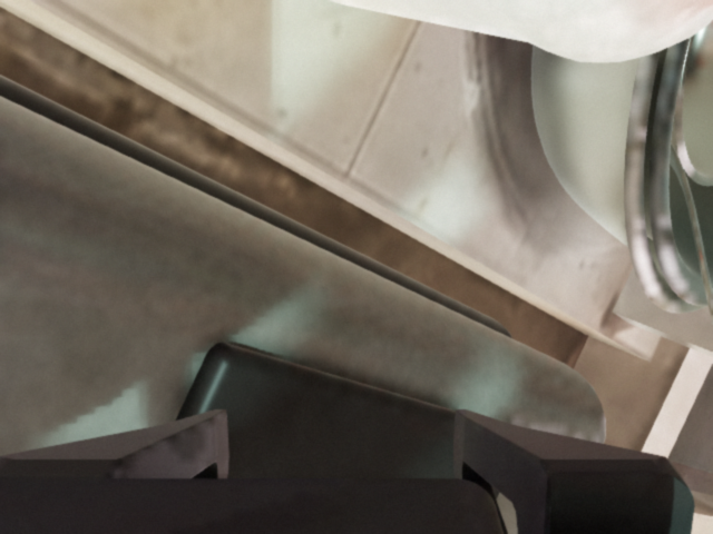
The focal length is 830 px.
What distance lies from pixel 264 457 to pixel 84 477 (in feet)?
0.520

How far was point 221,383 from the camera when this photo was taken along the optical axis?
0.241m

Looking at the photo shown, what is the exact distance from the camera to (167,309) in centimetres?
23.0

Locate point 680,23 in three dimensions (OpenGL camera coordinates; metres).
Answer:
(0.104, 0.078, -0.266)

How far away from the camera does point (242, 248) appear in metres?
0.257

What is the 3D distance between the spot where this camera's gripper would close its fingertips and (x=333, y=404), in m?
0.090

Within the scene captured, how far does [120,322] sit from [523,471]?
129 mm

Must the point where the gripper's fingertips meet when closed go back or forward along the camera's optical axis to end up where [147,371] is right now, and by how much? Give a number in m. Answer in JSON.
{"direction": "forward", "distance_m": 0.039}

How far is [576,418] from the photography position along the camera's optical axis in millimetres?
444

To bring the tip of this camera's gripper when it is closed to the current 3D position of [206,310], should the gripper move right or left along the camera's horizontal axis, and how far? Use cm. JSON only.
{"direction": "left", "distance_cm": 4.0}

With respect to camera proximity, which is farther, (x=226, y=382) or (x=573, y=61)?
(x=573, y=61)

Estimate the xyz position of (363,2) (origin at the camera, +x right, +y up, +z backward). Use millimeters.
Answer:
(3, 105, -330)

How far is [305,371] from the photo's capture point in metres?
0.269

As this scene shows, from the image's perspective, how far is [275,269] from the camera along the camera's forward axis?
10.52 inches

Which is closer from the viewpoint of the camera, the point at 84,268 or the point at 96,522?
the point at 96,522

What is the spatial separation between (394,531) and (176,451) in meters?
0.056

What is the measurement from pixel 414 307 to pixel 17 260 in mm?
179

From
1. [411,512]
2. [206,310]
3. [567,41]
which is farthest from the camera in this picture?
[567,41]

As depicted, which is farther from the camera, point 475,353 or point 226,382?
point 475,353

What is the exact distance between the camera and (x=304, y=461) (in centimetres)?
27.9

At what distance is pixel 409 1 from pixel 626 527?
22.7cm

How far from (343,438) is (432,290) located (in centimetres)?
20.6

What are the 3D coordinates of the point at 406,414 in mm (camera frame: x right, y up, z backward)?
(19, -56, -312)

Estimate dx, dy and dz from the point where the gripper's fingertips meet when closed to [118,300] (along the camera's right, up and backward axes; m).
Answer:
(-0.059, 0.030, -0.026)

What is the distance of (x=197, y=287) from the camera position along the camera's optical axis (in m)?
0.237

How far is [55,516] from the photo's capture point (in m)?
0.105

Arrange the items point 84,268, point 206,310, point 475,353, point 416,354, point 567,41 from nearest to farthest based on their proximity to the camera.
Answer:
1. point 84,268
2. point 206,310
3. point 567,41
4. point 416,354
5. point 475,353
